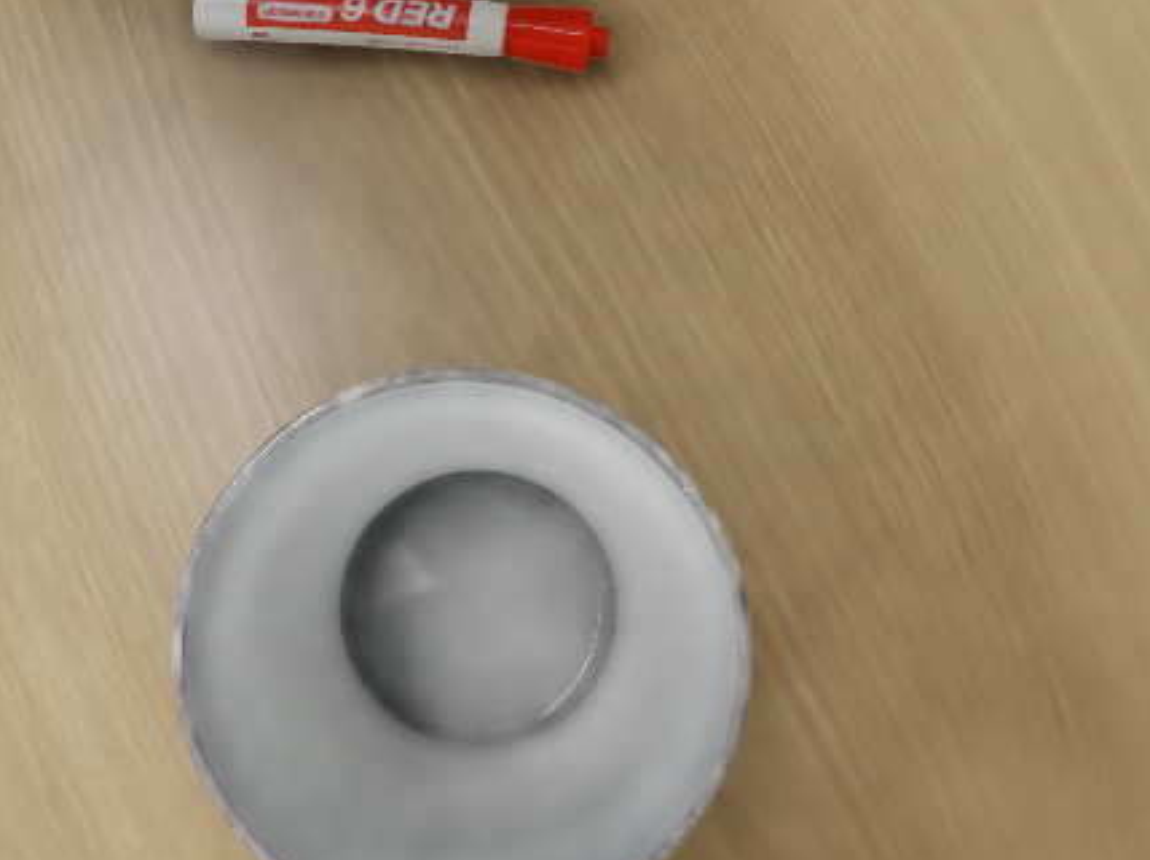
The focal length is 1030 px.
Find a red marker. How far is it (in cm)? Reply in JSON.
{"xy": [427, 20], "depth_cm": 27.1}
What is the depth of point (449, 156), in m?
0.284
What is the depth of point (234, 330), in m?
0.281
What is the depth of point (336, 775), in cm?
19.9
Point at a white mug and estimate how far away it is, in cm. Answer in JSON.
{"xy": [381, 711], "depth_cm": 25.7}
